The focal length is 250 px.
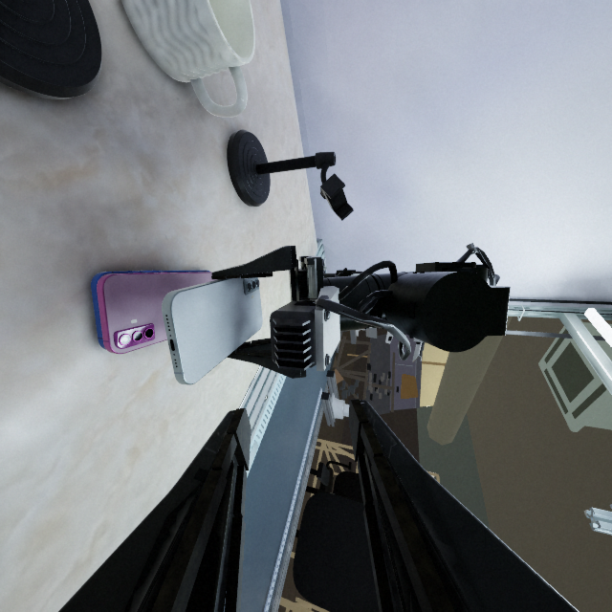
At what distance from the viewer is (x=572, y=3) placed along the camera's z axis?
1.538 ft

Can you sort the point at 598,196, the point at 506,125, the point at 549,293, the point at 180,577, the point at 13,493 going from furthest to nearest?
the point at 549,293
the point at 598,196
the point at 506,125
the point at 13,493
the point at 180,577

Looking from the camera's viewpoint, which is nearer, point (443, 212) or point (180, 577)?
point (180, 577)

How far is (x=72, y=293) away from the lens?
7.78 inches

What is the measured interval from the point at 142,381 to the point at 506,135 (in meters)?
0.900

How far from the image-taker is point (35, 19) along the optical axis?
156mm

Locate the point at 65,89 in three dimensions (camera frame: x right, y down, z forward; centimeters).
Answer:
(-17.0, -15.3, 17.5)

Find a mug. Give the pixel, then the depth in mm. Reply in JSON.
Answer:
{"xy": [173, 33], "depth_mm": 229}

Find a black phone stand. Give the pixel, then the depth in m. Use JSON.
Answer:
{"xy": [244, 158], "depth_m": 0.381}

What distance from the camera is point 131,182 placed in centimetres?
23.8

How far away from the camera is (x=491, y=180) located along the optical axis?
677 mm

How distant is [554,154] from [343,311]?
2.732 feet

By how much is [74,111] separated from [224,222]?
190 mm

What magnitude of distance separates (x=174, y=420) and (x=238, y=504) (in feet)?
0.876

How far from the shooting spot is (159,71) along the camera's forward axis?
260mm

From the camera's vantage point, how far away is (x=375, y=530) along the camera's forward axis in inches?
3.07

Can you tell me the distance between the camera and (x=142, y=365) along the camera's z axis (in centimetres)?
25.8

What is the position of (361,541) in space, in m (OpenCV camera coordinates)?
(0.311, 1.312, 1.382)

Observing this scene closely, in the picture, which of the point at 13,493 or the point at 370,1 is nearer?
the point at 13,493
